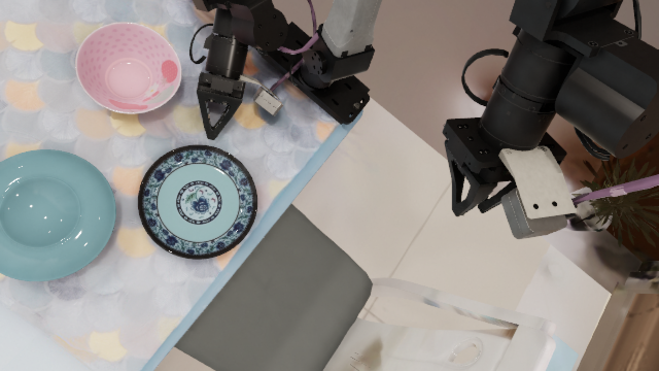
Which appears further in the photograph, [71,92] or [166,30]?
[166,30]

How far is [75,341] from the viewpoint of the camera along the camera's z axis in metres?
0.691

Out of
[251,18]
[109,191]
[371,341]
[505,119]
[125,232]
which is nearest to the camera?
[505,119]

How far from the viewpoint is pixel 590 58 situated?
0.354 m

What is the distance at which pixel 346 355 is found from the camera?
1062 mm

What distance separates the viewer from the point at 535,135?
43.0 cm

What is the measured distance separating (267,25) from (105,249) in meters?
0.403

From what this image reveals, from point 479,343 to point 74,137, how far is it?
0.734 metres

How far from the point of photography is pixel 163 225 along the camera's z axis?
29.52 inches

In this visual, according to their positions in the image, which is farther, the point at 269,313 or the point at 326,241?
the point at 326,241

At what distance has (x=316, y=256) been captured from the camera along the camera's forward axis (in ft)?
3.709

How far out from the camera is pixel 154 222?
74.4 cm

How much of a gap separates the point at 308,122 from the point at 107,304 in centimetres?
42.9

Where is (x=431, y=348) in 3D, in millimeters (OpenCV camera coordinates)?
(189, 301, 902)

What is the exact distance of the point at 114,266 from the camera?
0.725 meters

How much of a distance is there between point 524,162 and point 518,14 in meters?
0.127

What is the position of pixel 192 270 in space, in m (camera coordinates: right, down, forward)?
(-0.211, 0.131, 0.752)
